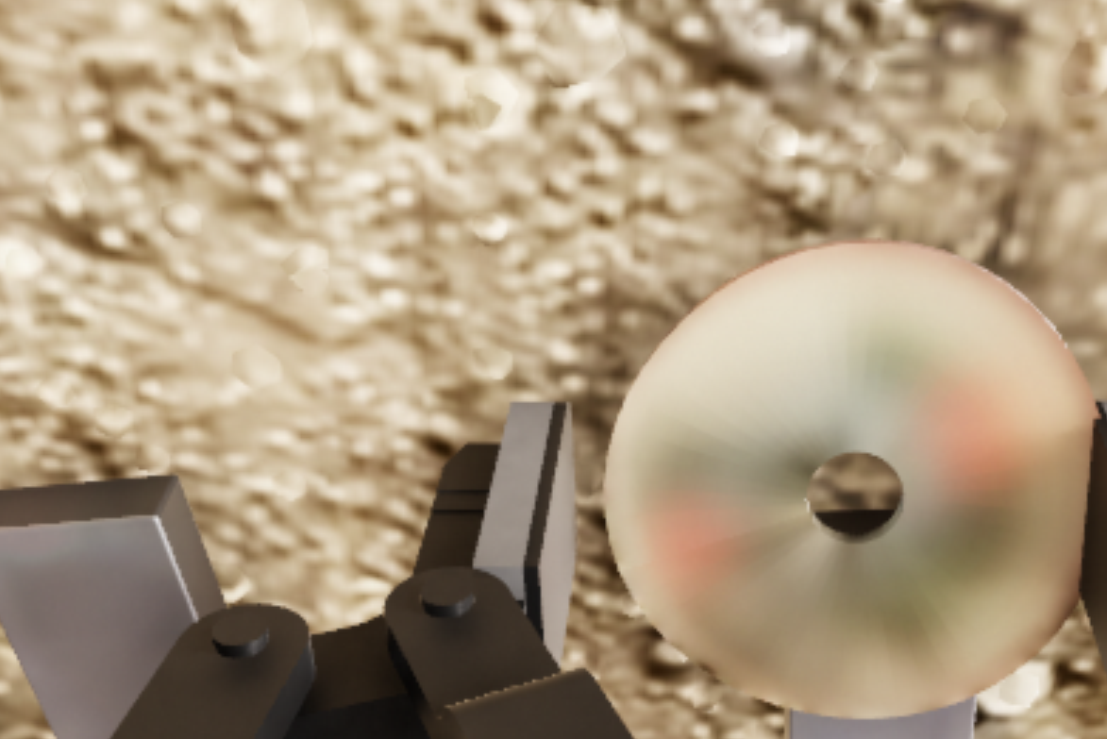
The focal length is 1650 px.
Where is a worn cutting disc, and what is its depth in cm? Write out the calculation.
Location: (697, 420)
Edge pixels: (609, 450), (1087, 502)
Size in pixels = sqrt((1087 - 609)^2 + (502 - 450)^2) = 481 px
Physical size ≈ 5.6 cm
Depth = focal length * physical size / size in pixels = 1650 * 5.6 / 481 = 19.2 cm
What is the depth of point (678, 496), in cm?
19.3
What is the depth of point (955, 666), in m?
0.20
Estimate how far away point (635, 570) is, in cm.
19.7
